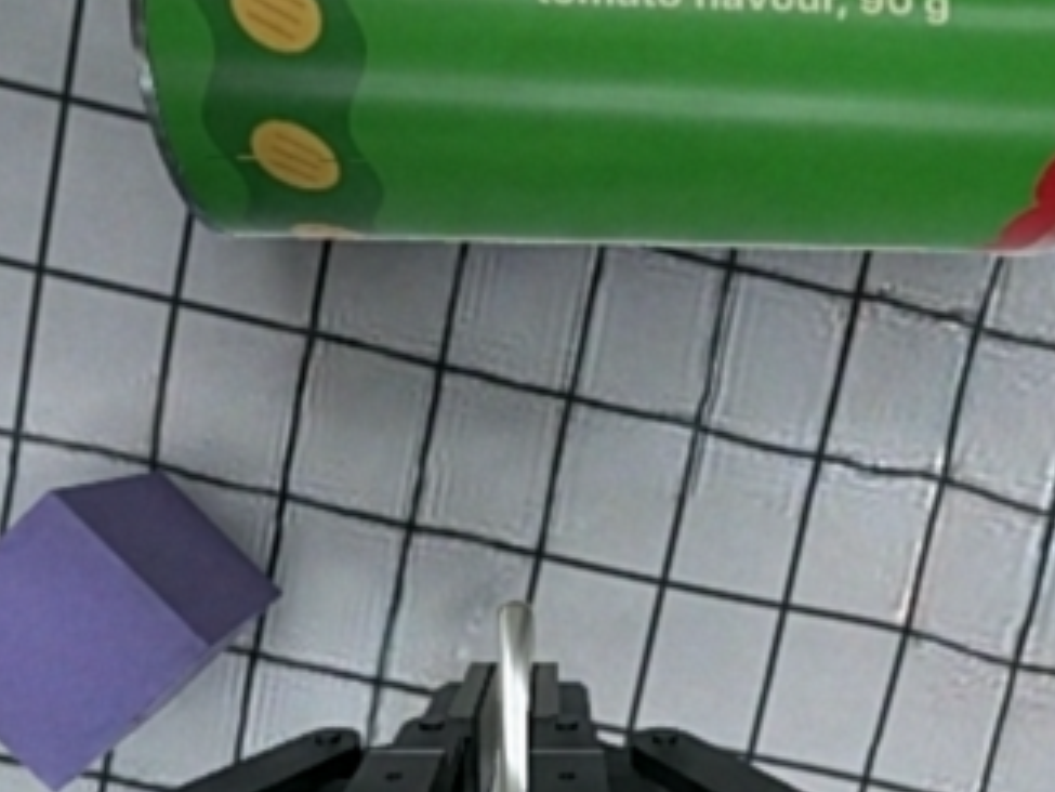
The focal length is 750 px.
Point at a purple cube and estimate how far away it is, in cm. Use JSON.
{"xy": [24, 667], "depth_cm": 17.3}
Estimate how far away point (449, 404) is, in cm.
22.1
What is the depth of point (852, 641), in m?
0.232
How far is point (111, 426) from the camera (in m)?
0.219
